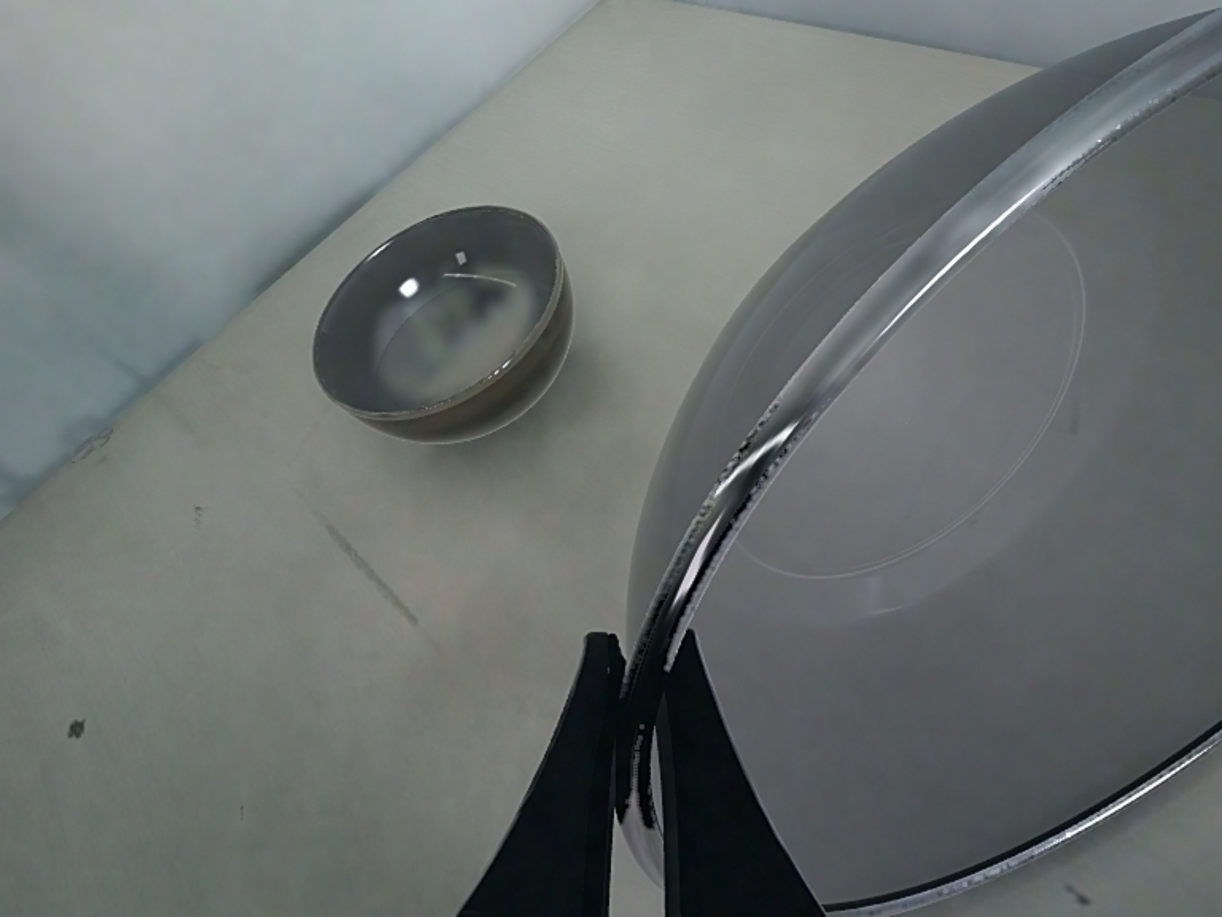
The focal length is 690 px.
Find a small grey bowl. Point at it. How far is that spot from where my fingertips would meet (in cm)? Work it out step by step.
Where the fingertips would meet: at (639, 668), depth ≈ 12.6 cm
Small grey bowl: at (506, 319), depth ≈ 37.3 cm
Forward = object depth - fingertip depth = 37.3 - 12.6 = 24.7 cm
Right of the fingertips ≈ -7.2 cm
Down from the fingertips ≈ -11.3 cm
Total distance = √(forward² + right² + down²) = √(24.7² + (-7.2)² + (-11.3)²) = 28.1 cm
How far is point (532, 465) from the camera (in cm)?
35.9
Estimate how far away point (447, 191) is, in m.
0.513
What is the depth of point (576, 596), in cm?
31.3
